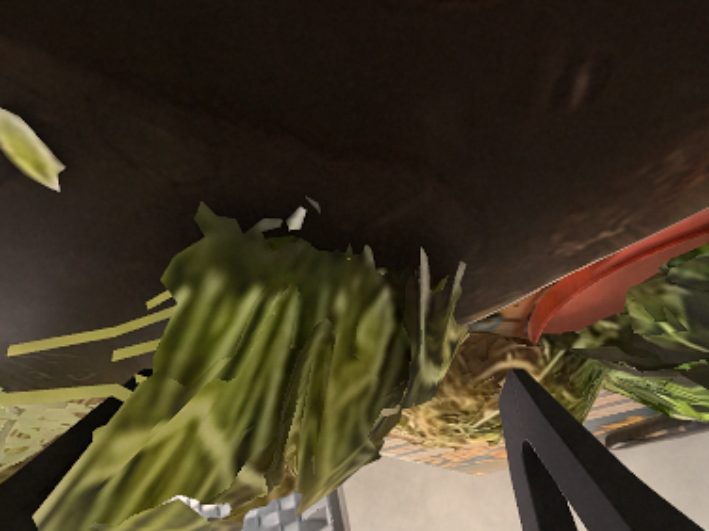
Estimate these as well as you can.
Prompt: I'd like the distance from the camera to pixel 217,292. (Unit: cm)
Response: 6.8 centimetres

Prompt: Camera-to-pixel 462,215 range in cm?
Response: 8.9 centimetres

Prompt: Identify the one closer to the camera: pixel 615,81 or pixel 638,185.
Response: Pixel 615,81

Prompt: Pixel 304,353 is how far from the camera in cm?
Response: 7.3 centimetres

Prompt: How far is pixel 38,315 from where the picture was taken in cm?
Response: 10.3 centimetres

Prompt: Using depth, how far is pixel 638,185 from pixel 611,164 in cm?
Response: 1.2 centimetres

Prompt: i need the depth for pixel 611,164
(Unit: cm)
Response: 8.1 centimetres

